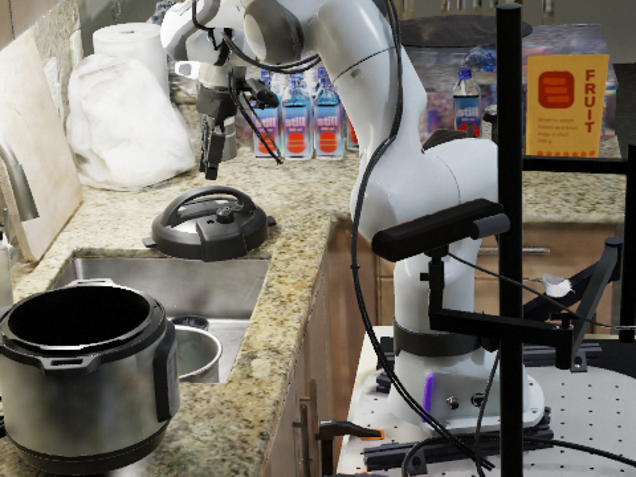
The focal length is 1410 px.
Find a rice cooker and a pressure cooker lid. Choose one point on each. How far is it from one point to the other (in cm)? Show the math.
Rice cooker: pixel (65, 406), depth ≈ 189.2 cm
Pressure cooker lid: pixel (202, 240), depth ≈ 259.9 cm
Difference across the image ≈ 28.3 cm
Depth difference = 259.9 - 189.2 = 70.7 cm
Total distance = √(difference across the image² + depth difference²) = √(28.3² + 70.7²) = 76.2 cm
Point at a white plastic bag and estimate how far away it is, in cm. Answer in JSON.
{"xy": [126, 117], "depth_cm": 291.3}
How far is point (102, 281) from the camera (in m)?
2.10
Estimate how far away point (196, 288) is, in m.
2.71
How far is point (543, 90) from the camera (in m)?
2.94
